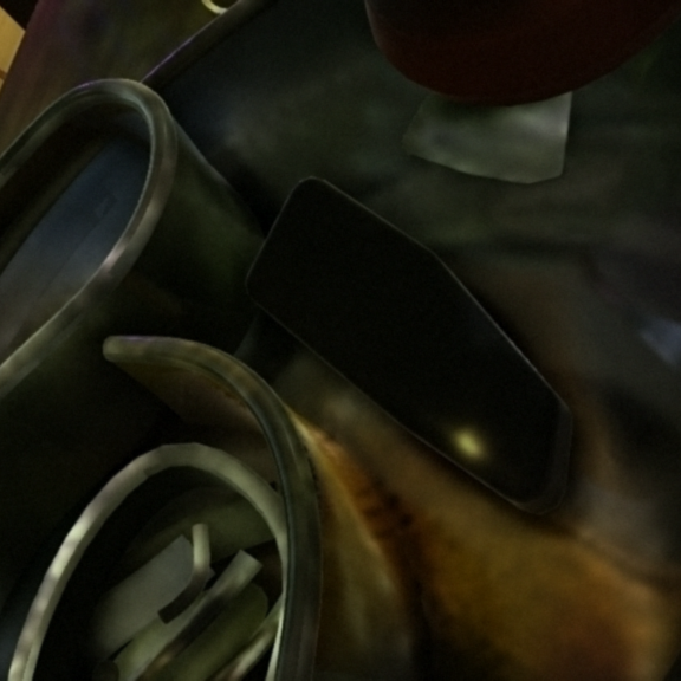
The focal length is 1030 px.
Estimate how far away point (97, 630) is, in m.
0.207
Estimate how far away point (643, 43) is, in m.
0.118
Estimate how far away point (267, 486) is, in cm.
18.6
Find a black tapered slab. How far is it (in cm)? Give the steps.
Location: (389, 311)
Edges: (376, 405), (470, 293)
Size in the image = sqrt((470 - 376)^2 + (405 - 293)^2) = 146 px
True size ≈ 2.7 cm
Depth = focal length * true size / size in the image = 1030 * 2.7 / 146 = 19.0 cm
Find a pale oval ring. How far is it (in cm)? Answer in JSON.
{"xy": [59, 598], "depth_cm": 19.4}
